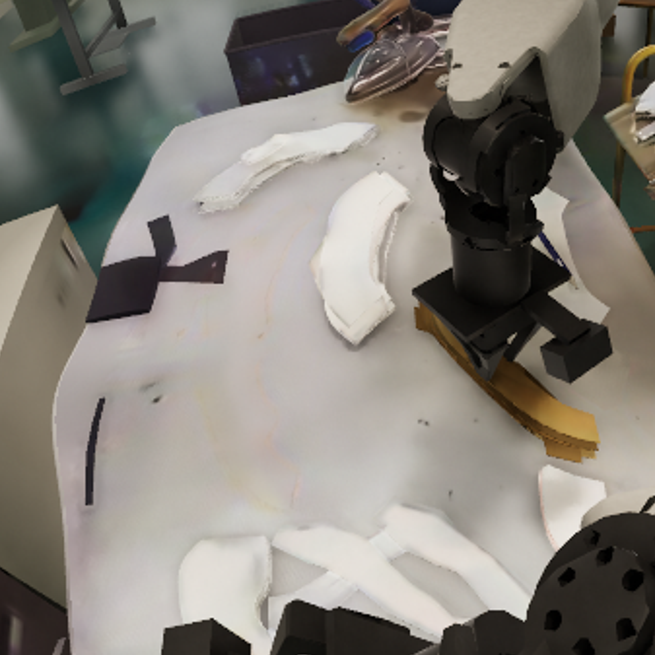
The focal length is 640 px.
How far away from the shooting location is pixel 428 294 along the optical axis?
1.540ft

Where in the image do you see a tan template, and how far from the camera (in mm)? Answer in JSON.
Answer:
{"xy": [587, 428], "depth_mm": 473}

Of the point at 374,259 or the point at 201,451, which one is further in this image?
the point at 374,259

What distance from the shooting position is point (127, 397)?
641 mm

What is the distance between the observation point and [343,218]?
29.06 inches

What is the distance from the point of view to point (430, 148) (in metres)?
0.388

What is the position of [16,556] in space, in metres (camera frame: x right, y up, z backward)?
(-0.392, -0.258, -0.691)

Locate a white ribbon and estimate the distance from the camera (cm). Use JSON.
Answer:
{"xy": [411, 535], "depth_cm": 47.2}

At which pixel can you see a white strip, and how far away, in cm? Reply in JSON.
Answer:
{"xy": [343, 554], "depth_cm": 47.3}

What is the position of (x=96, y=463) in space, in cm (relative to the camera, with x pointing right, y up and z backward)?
(-22.9, -12.4, -59.3)

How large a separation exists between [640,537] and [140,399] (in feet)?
1.809

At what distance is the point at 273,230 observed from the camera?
77.4cm

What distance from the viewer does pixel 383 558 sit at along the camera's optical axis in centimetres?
46.4

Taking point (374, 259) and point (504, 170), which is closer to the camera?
point (504, 170)

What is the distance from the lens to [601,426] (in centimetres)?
50.2

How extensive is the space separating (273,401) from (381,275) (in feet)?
0.584

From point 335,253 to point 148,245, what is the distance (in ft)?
0.879

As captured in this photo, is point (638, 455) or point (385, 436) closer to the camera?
point (638, 455)

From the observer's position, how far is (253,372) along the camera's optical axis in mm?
625

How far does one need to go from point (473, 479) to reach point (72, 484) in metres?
0.380
